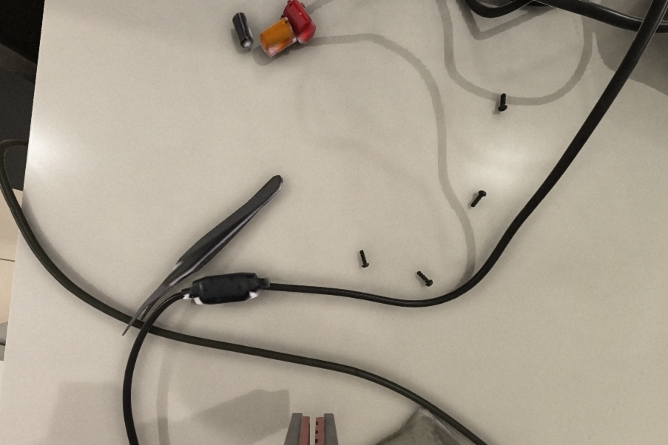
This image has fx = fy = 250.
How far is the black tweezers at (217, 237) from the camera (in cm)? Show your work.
Actual span ≈ 9.8 cm
Edge pixels: (134, 314), (282, 178)
Span in pixels = √((282 − 134)² + (314 − 178)²) = 201 px
Depth = focal length × actual span ÷ span in pixels = 250 × 9.8 ÷ 201 = 12.2 cm
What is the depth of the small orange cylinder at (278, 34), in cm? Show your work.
Actual span ≈ 1.6 cm
Edge pixels: (261, 46), (291, 27)
Span in pixels = √((291 − 261)² + (46 − 27)²) = 36 px
Depth = focal length × actual span ÷ span in pixels = 250 × 1.6 ÷ 36 = 11.1 cm
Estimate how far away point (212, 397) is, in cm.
13.4
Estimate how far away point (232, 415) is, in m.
0.14
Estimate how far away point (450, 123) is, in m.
0.13
